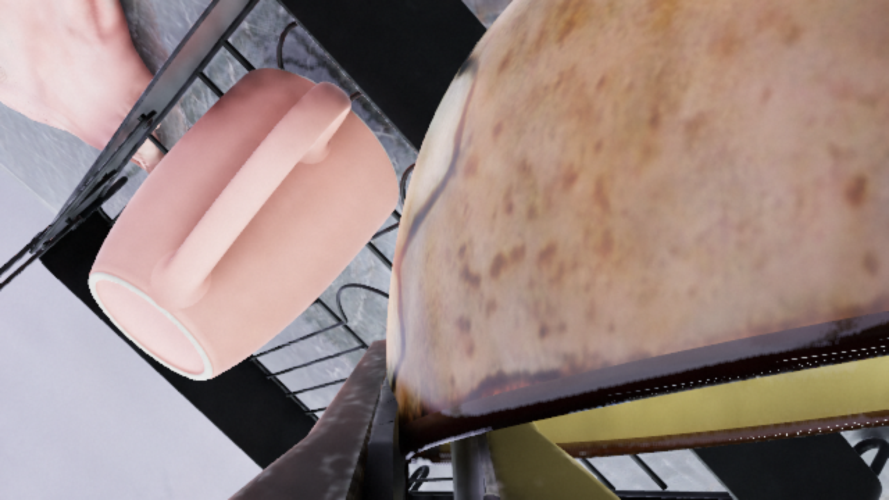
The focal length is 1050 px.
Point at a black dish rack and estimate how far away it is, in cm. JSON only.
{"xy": [72, 239], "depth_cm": 64.4}
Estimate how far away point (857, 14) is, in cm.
8.1
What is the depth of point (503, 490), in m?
0.092
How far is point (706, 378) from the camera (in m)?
0.080
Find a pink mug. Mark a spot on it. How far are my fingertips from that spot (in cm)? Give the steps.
Where the fingertips would meet: pixel (428, 329), depth ≈ 14.3 cm
Pink mug: pixel (188, 297), depth ≈ 35.9 cm
Ahead = object depth − fingertip depth = 35.9 − 14.3 = 21.6 cm
Right of the fingertips ≈ -8.6 cm
Down from the fingertips ≈ 0.6 cm
Total distance = √(ahead² + right² + down²) = √(21.6² + (-8.6)² + 0.6²) = 23.3 cm
